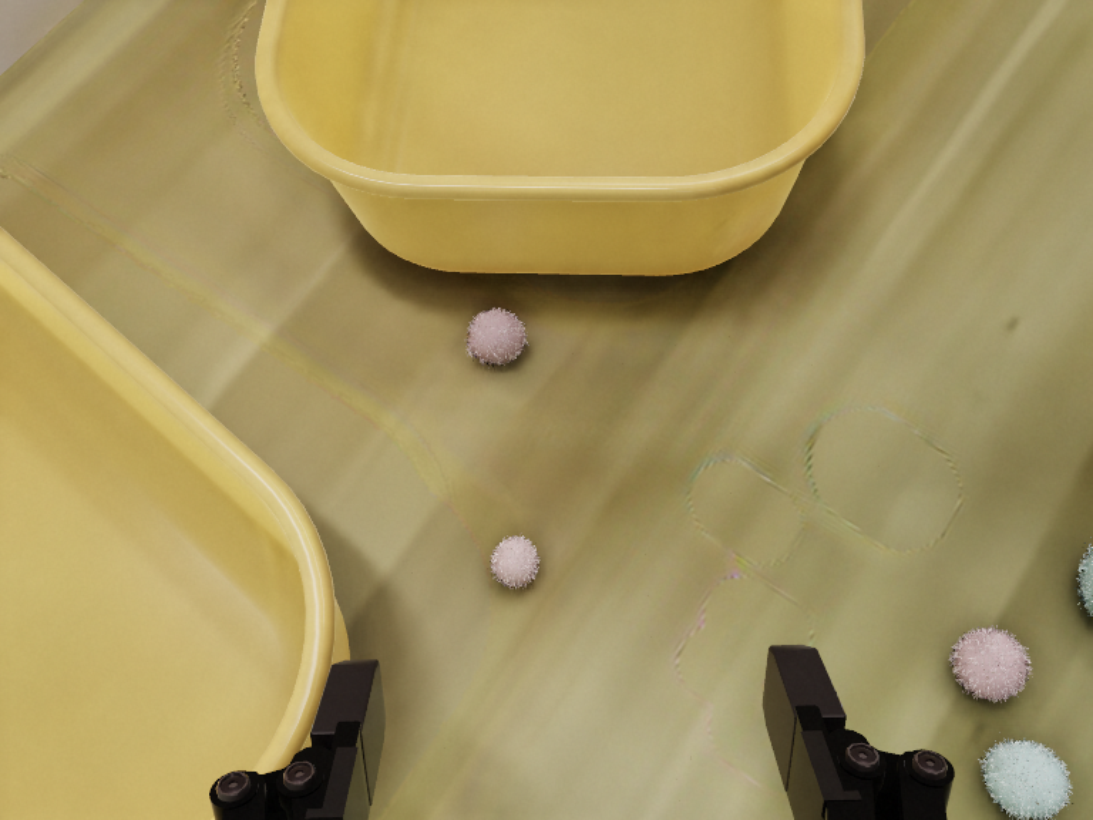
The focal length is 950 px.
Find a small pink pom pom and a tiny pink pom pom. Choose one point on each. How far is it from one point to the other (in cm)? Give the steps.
Small pink pom pom: pixel (487, 336), depth ≈ 28.4 cm
Tiny pink pom pom: pixel (508, 561), depth ≈ 26.0 cm
Gap in the image plane ≈ 6.4 cm
Depth gap = 28.4 − 26.0 = 2.4 cm
Total distance = √(gap in the image plane² + depth gap²) = √(6.4² + 2.4²) = 6.8 cm
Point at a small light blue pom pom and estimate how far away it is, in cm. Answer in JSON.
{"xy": [1022, 768], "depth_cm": 22.4}
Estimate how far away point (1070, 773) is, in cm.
23.8
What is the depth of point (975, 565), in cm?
26.0
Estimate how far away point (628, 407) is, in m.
0.287
